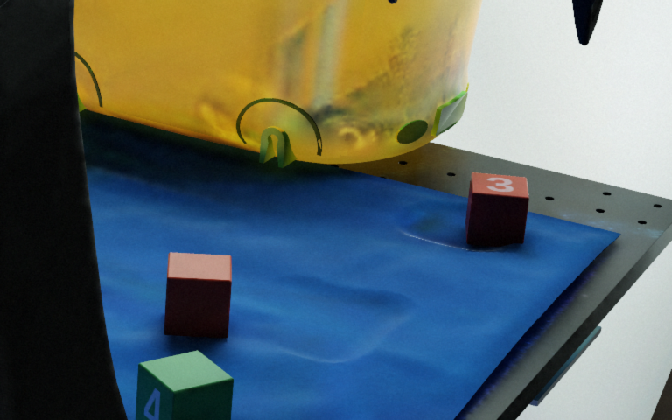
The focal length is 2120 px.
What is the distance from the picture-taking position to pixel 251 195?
1150 millimetres

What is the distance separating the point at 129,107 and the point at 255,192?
10.5 centimetres

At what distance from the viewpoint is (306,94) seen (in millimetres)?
1158

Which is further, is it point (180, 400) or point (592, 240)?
point (592, 240)

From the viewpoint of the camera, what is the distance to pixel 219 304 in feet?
3.202

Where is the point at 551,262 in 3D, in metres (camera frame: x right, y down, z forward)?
(0.111, 0.027, 1.086)

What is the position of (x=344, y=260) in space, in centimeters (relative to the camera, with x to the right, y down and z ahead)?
(0.4, 2.5, 106.9)

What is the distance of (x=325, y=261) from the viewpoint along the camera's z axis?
1.067 m

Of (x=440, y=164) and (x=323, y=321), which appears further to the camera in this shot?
(x=440, y=164)

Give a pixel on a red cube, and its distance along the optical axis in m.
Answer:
(507, 197), 1.099 m

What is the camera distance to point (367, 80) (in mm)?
1162

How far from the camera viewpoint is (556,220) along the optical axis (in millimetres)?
1148

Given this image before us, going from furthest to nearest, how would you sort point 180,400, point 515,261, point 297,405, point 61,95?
point 515,261, point 297,405, point 180,400, point 61,95

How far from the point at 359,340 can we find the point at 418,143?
24.4 centimetres

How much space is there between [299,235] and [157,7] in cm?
16.7

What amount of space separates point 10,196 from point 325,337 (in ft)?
1.772

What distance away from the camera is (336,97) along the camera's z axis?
3.809 feet

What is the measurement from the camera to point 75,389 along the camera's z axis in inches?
19.97
